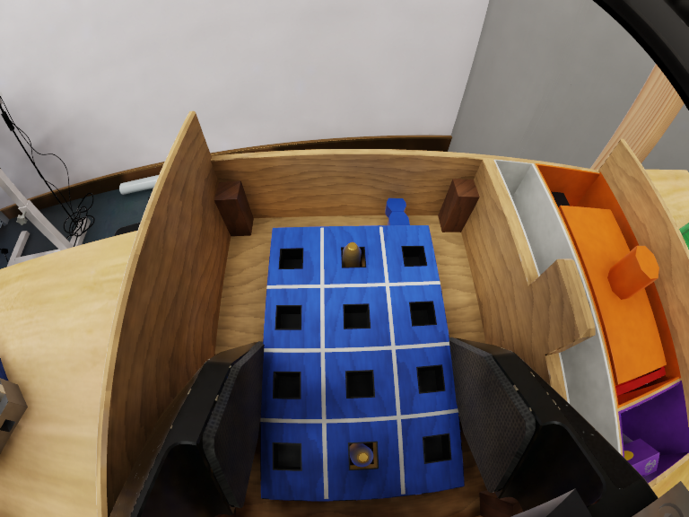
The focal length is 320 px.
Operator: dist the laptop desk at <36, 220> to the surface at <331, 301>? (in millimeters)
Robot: 1138 mm.
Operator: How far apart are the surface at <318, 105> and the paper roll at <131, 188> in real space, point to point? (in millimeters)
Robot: 752 mm.
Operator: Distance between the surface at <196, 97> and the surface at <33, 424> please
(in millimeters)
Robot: 974 mm.
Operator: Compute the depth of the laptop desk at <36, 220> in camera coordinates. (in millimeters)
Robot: 679 mm.
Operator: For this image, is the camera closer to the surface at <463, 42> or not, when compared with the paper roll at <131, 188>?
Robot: Yep.
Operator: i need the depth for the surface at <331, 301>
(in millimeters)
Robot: 105 mm.
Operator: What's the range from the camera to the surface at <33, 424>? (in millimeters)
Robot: 87 mm.
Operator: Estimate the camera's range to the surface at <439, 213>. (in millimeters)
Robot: 143 mm.
